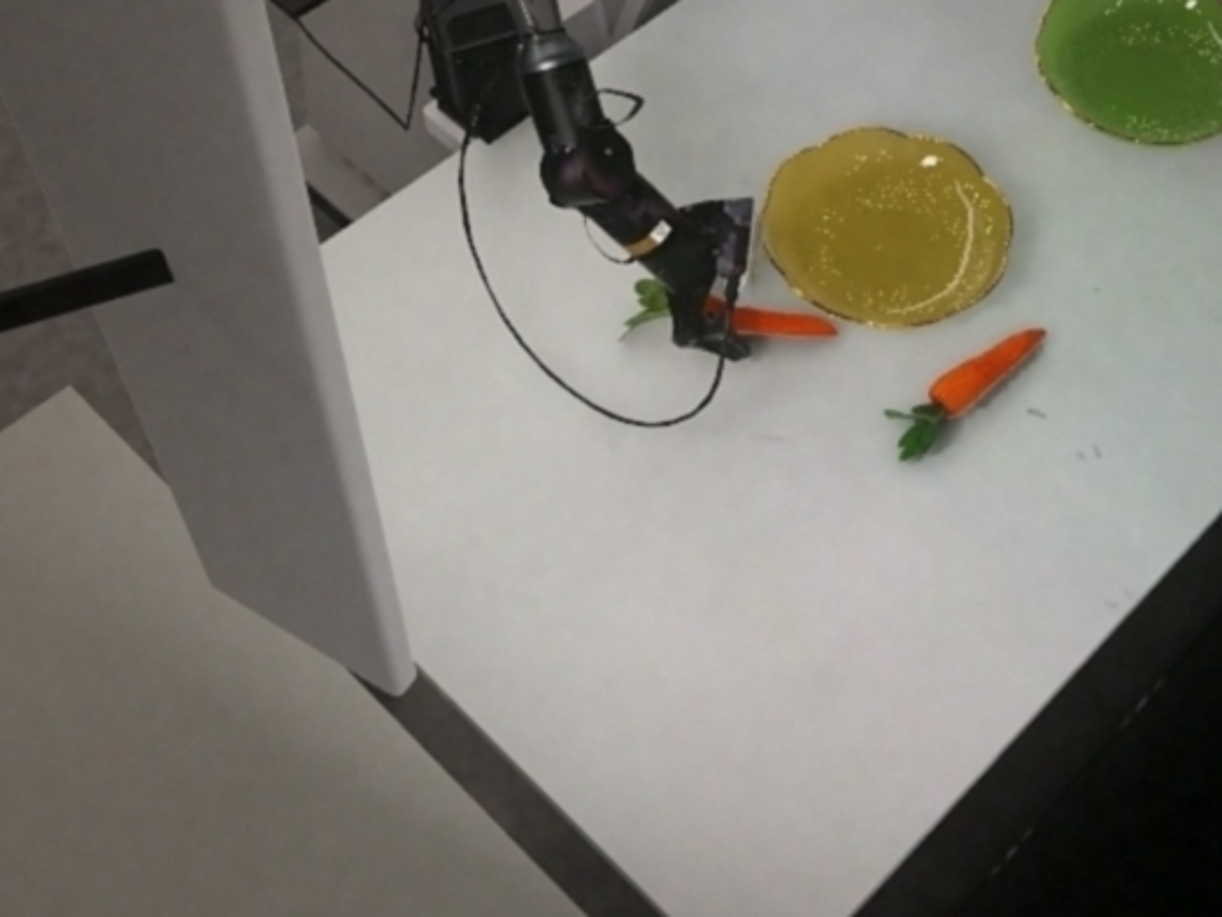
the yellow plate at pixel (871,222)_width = 0.8 feet.
